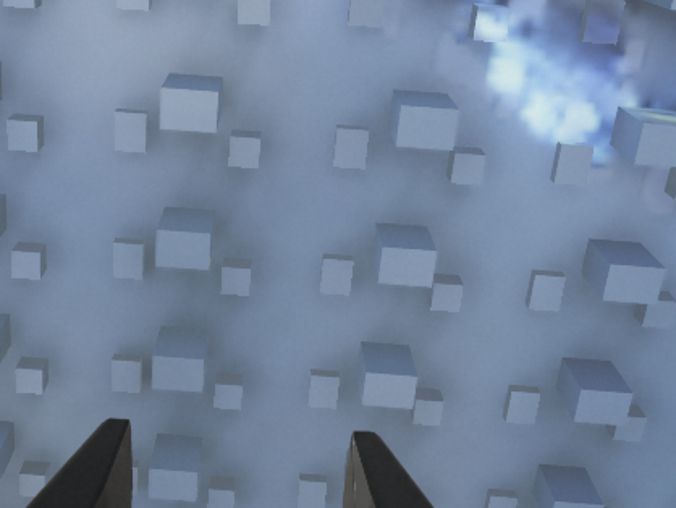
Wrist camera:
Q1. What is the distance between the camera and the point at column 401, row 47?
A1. Maybe 14.2 centimeters.

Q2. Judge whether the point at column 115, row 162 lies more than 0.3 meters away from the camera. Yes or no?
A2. No.

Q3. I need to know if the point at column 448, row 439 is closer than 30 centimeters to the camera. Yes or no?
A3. Yes.

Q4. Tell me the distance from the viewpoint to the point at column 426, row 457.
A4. It's about 17.6 centimeters away.

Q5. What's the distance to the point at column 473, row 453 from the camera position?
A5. Roughly 17.6 centimeters from the viewpoint.

